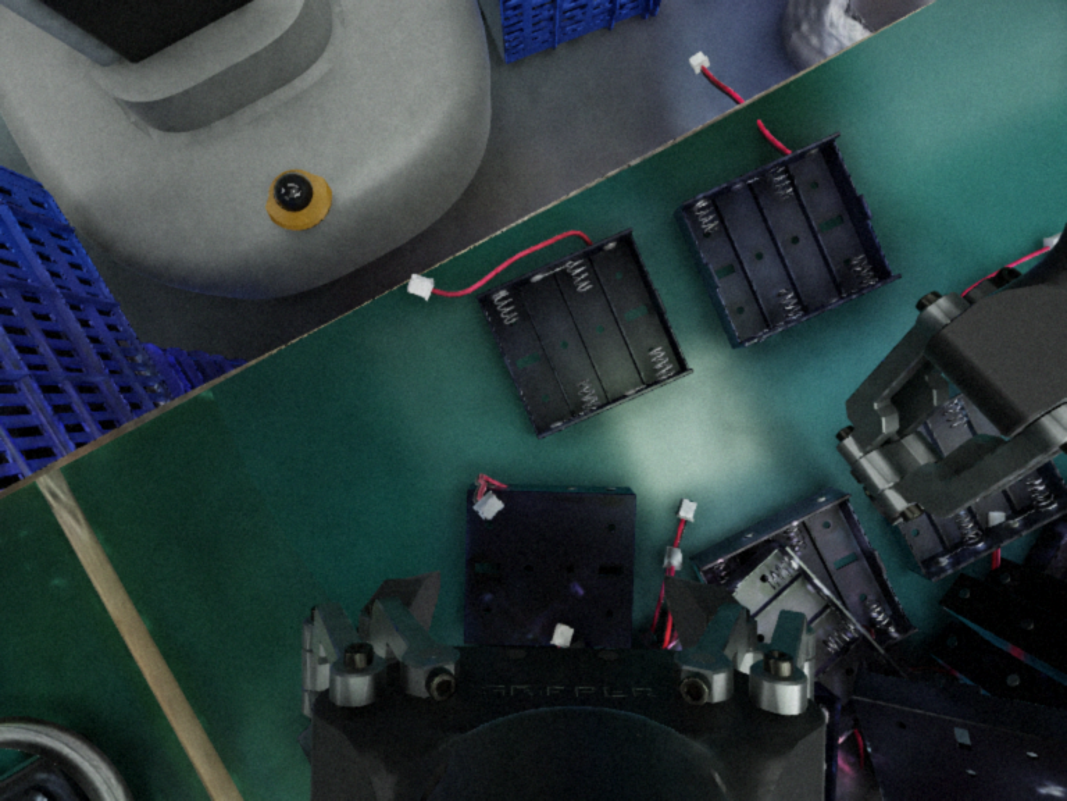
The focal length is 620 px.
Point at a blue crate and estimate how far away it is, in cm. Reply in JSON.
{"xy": [36, 401], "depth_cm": 48.2}
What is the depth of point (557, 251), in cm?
24.3
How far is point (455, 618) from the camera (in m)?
0.247
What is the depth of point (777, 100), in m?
0.241
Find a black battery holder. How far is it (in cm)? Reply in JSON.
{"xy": [534, 512], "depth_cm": 23.0}
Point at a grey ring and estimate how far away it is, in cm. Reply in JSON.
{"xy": [77, 751], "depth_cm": 22.5}
